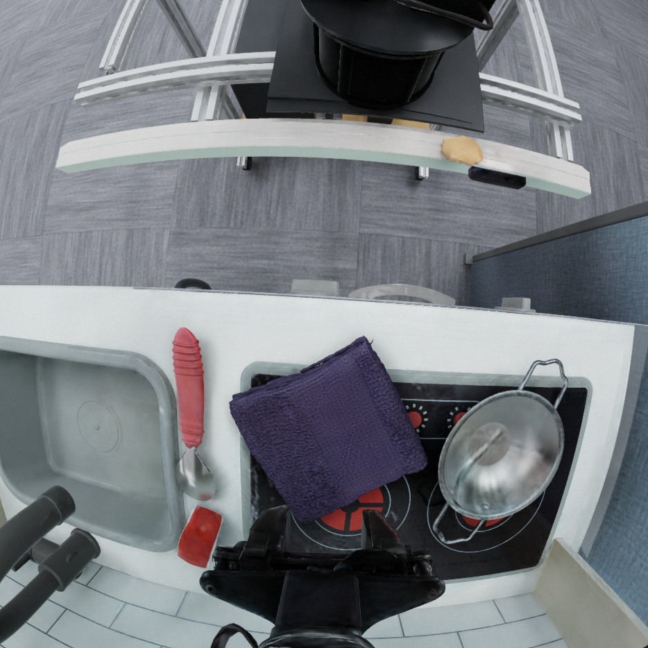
Kindly provide the distance between the red-handled spoon seen at (193, 428) and the oven door handle seen at (437, 297). [meters] Answer in JSON. -> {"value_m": 0.283}
Check the photo: how much farther is the surface at (21, 428) than the folded purple towel seen at (353, 450)? [meters] Answer in JSON. -> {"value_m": 0.065}
How much more depth does the oven door handle seen at (437, 297) have than the red-handled spoon seen at (193, 428)? [meters] Answer in JSON. -> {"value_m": 0.146}
How much further from the lens than the surface at (590, 336) is the surface at (137, 116)? [meters] Answer in JSON. -> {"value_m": 0.624}
